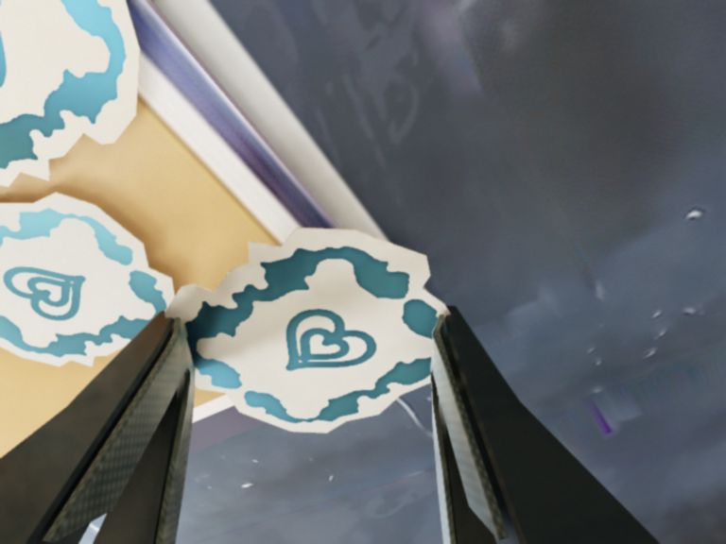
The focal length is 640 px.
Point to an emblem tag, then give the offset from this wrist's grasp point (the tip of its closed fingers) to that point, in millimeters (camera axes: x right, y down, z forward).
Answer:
[332,289], offset (4, -10, -13)

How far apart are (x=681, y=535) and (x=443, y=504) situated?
192 mm

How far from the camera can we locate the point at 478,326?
0.177m

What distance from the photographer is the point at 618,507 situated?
7.8cm

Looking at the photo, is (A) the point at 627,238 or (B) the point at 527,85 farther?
(A) the point at 627,238

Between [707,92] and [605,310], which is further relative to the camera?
[605,310]

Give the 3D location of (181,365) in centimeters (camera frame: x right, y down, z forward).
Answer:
(-3.4, 1.7, 11.9)

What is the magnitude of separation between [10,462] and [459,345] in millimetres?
70

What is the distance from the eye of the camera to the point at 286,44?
0.124 metres

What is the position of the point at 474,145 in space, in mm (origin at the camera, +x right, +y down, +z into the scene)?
(24, -27, 139)

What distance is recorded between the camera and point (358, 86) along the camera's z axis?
0.129 metres

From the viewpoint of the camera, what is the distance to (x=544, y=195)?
14.7cm

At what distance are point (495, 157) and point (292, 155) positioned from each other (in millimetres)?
44

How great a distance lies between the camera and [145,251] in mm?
152

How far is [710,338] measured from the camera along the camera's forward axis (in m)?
0.180

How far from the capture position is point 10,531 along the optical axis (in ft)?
0.245

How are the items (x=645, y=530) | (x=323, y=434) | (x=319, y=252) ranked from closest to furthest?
(x=645, y=530) → (x=319, y=252) → (x=323, y=434)

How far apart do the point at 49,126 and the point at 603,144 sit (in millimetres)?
115
